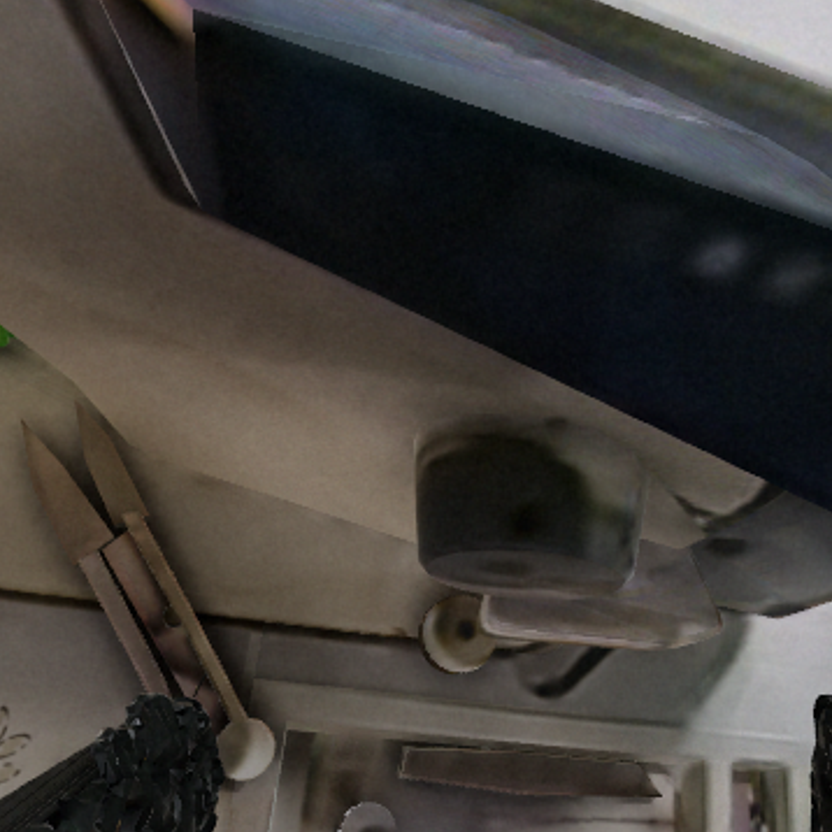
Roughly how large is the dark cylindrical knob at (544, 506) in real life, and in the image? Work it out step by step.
Actual size ≈ 4.9 cm
Opposite edges: (416, 506), (645, 506)
Size in pixels = 645 − 416 = 229 px
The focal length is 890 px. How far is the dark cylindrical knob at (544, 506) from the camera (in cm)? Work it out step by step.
Distance from the camera = focal length × actual size ÷ size in pixels = 890 × 4.9 ÷ 229 = 19.0 cm
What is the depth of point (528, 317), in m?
0.138
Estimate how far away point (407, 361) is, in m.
0.170
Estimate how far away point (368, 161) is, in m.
0.116
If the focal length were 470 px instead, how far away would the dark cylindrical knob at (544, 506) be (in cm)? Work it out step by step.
Distance from the camera = focal length × actual size ÷ size in pixels = 470 × 4.9 ÷ 229 = 10.1 cm
